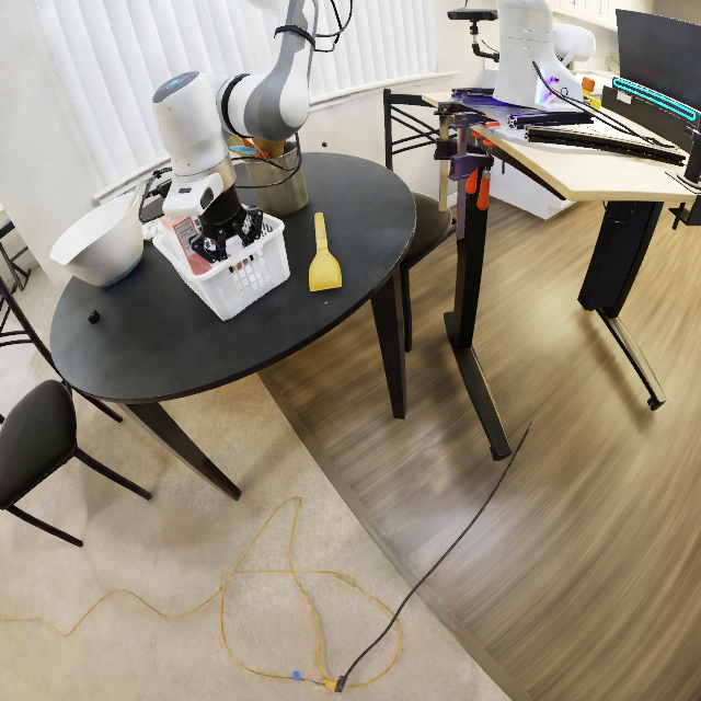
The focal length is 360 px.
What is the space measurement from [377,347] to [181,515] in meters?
1.041

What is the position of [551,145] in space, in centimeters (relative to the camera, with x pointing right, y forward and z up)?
(33.4, 47.3, 34.2)

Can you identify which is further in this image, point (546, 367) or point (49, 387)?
point (546, 367)

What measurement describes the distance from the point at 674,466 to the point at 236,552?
64.92 inches

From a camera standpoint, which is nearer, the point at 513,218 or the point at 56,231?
the point at 56,231

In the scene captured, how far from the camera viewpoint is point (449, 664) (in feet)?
2.437

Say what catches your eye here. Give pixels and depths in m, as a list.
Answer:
- wide wooden spatula [320,271]: 0.675 m
- large white mixing bowl [101,240]: 0.665 m
- white basket [231,290]: 0.599 m

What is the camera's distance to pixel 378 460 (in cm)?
121.5

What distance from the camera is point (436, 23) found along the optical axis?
4.239 feet

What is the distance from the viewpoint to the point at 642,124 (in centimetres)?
61.8

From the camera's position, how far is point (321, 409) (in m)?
1.381

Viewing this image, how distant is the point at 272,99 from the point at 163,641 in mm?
1486

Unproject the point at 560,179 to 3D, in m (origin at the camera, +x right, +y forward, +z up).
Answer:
(0.291, 0.407, 0.238)

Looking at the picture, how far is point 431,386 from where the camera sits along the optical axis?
1.377 m

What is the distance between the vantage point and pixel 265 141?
0.669 meters

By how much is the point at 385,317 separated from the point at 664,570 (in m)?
1.292

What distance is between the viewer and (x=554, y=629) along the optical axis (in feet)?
2.433

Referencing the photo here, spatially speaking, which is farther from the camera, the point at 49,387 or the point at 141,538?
the point at 141,538
